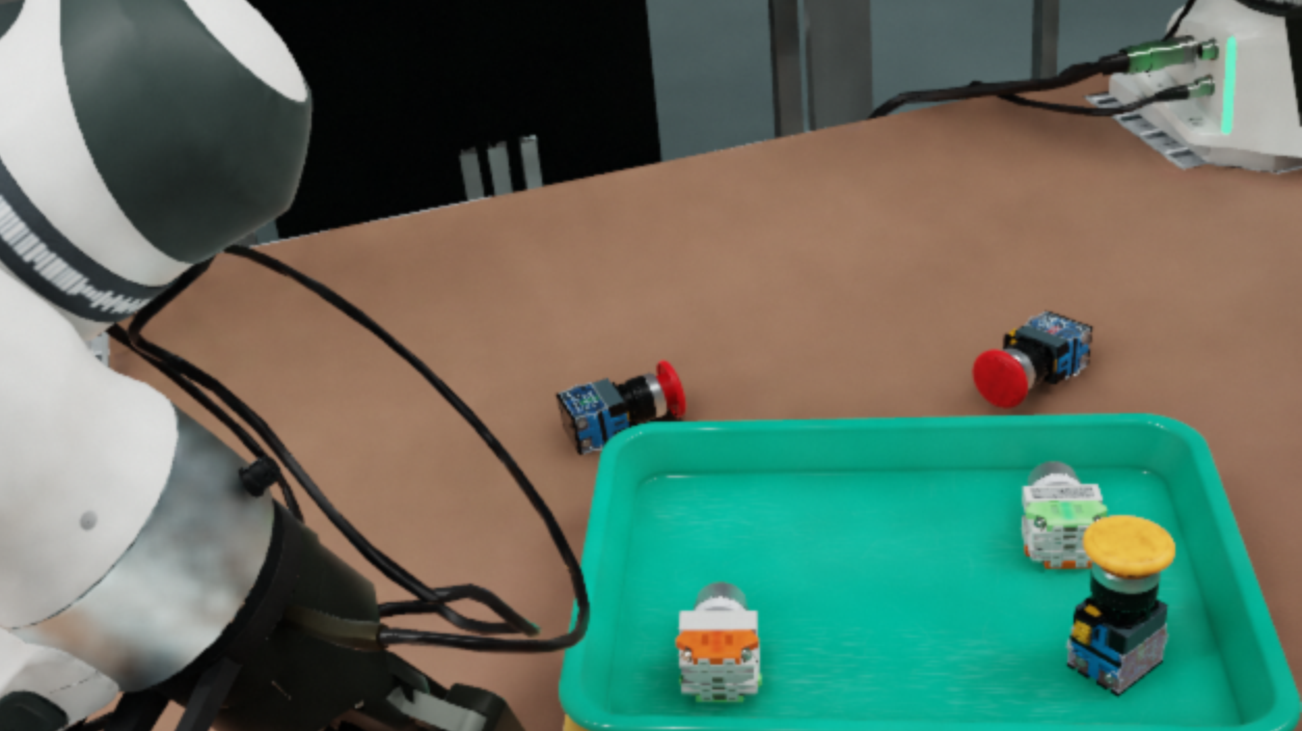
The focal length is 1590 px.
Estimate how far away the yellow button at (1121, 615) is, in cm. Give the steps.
True size: about 8.3 cm
Endpoints: (1110, 689), (1136, 517)
Size in pixels = sqrt((1136 - 1110)^2 + (689 - 517)^2) = 174 px
Depth = focal length * true size / size in pixels = 1590 * 8.3 / 174 = 75.8 cm
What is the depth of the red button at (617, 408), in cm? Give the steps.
True size: about 8.1 cm
Endpoints: (563, 424), (682, 390)
Size in pixels = sqrt((682 - 563)^2 + (424 - 390)^2) = 124 px
Depth = focal length * true size / size in pixels = 1590 * 8.1 / 124 = 103.9 cm
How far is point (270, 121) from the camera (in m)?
0.497
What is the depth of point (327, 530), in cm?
99.8
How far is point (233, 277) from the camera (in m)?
1.316
